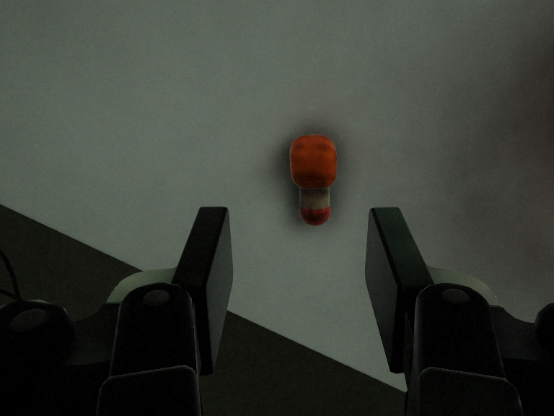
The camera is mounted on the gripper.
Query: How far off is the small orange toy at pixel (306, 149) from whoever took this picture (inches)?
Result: 7.1 inches
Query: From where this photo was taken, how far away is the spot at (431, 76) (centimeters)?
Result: 18.1 centimeters
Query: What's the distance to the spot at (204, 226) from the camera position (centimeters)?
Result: 11.6 centimeters
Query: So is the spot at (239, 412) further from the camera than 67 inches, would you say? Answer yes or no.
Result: no
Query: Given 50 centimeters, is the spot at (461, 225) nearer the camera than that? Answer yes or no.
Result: yes
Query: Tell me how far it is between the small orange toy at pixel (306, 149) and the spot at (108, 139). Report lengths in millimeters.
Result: 79 millimeters
